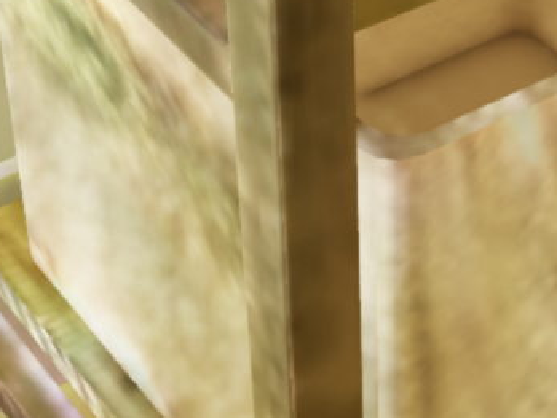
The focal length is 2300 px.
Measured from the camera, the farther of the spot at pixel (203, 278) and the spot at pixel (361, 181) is the spot at pixel (203, 278).
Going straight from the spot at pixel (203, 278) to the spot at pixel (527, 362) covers 12.9 centimetres.
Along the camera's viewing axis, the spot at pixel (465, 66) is 106.3 centimetres out.
